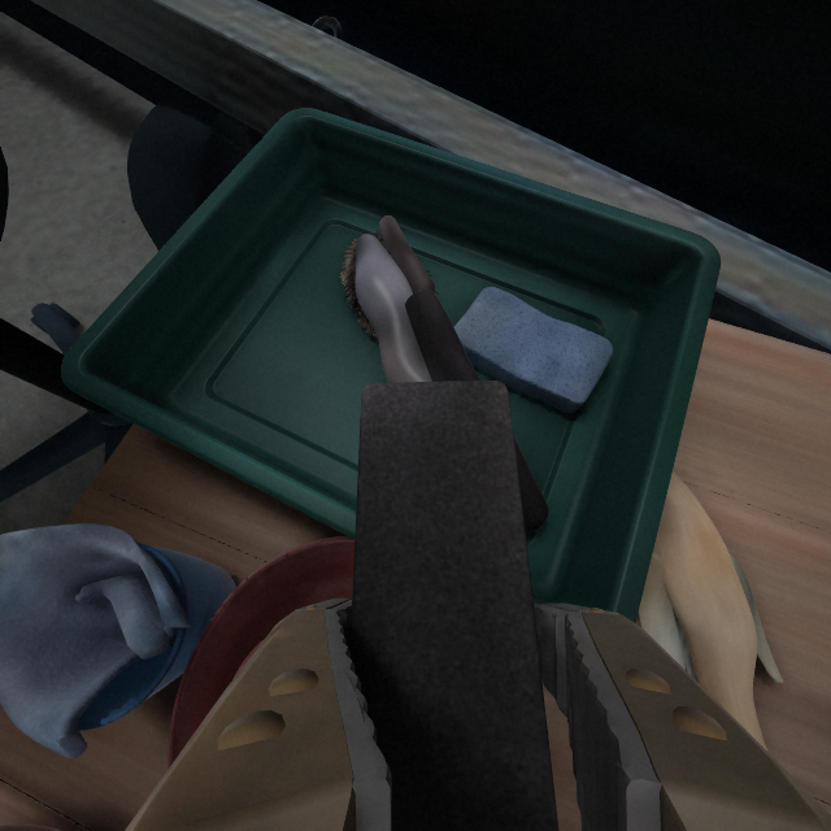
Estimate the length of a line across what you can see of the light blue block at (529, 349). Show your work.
True span ≈ 10.8 cm
Endpoints: (462, 318), (598, 381)
Span in pixels = √((598 - 462)² + (381 - 318)²) = 150 px
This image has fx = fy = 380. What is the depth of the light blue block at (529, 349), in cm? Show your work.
Distance = focal length × true span / span in pixels = 380 × 10.8 / 150 = 27.4 cm
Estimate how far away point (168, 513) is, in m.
0.257
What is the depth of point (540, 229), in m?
0.290
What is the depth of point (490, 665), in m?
0.099
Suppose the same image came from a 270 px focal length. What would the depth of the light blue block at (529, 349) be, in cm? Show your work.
Distance = focal length × true span / span in pixels = 270 × 10.8 / 150 = 19.4 cm
